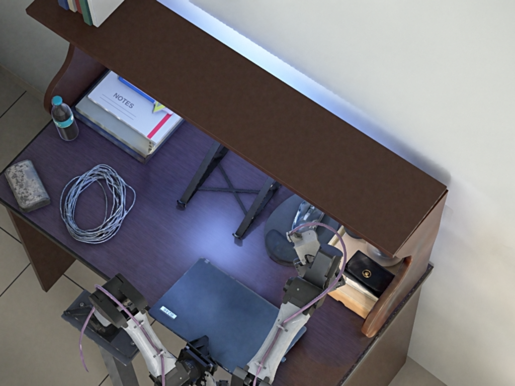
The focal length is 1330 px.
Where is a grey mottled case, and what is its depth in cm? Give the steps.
Pixel: (23, 170)
Edge pixels: (14, 163), (37, 208)
Span in pixels = √((37 − 14)² + (208 − 163)²) = 51 px
Actual span ≈ 14.1 cm
Distance = focal length × actual span / span in pixels = 1330 × 14.1 / 51 = 367.7 cm
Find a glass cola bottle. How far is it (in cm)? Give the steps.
Pixel: (63, 127)
Edge pixels: (54, 121), (72, 114)
Span in pixels = √((72 − 54)² + (121 − 114)²) = 19 px
Actual span ≈ 5.5 cm
Distance = focal length × actual span / span in pixels = 1330 × 5.5 / 19 = 385.0 cm
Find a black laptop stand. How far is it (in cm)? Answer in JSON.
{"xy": [266, 196], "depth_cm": 362.2}
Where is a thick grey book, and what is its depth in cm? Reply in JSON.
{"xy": [85, 108], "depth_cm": 371.4}
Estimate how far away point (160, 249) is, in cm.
356.7
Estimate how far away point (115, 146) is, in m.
3.713
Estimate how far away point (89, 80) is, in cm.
376.1
